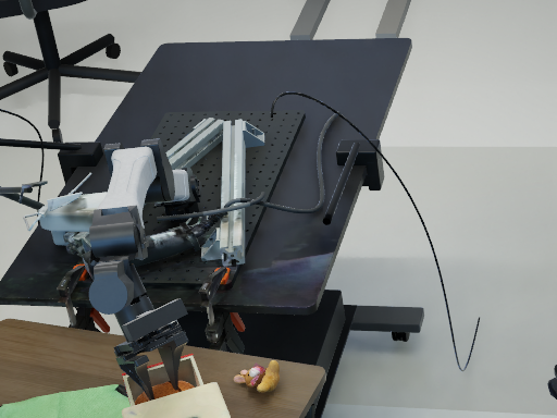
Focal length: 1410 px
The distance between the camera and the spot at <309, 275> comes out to 2.4 meters.
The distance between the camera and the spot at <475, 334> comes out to 3.4 meters.
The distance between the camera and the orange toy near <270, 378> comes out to 2.2 meters.
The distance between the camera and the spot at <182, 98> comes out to 3.1 meters.
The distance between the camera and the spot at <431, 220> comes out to 3.9 meters.
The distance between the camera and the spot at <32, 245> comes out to 2.7 meters.
